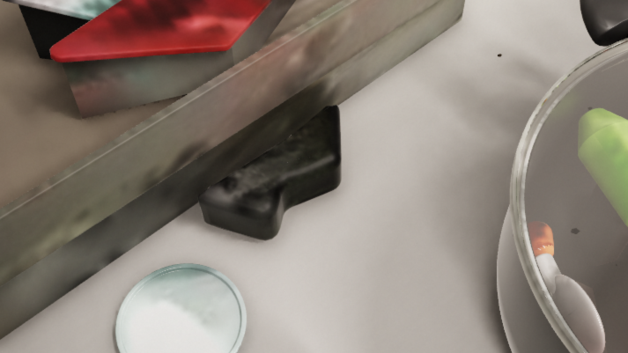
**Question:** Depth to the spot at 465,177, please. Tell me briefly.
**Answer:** Around 48.9 cm.

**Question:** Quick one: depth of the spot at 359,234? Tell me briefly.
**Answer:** Approximately 46.6 cm.

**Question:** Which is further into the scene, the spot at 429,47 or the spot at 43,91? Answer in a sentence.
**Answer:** The spot at 429,47 lies farther out.

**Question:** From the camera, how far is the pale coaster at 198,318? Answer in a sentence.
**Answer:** I'd say 43.2 cm.

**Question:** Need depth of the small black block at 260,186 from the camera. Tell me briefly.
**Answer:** 44.5 cm, roughly.

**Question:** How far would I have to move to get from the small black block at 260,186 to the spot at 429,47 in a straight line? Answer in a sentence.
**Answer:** I'd say 19.1 cm.

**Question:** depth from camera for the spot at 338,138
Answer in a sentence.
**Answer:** The spot at 338,138 sits about 47.0 cm away.

